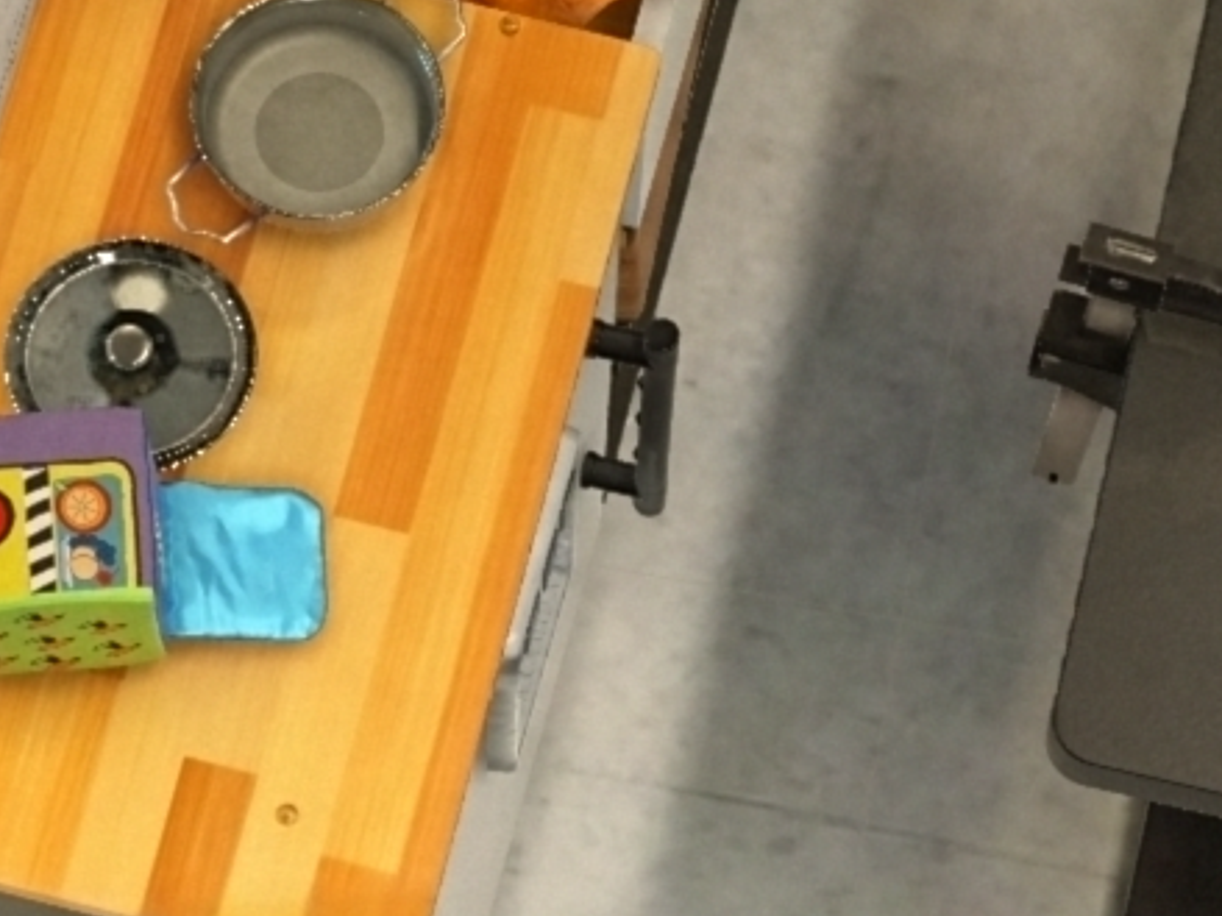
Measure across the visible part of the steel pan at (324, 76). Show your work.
True span ~ 9.9 cm
Edge pixels: (192, 79), (436, 140)
Span in pixels = sqrt((436 - 192)**2 + (140 - 79)**2) = 252 px
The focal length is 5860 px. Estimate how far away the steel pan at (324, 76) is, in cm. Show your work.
Distance from the camera = focal length * true span / span in pixels = 5860 * 9.9 / 252 = 230.2 cm
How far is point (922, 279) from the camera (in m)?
2.91
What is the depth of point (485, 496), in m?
2.26
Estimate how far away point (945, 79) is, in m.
2.95
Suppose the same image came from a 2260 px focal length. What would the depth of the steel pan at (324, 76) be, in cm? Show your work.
Distance from the camera = focal length * true span / span in pixels = 2260 * 9.9 / 252 = 88.8 cm
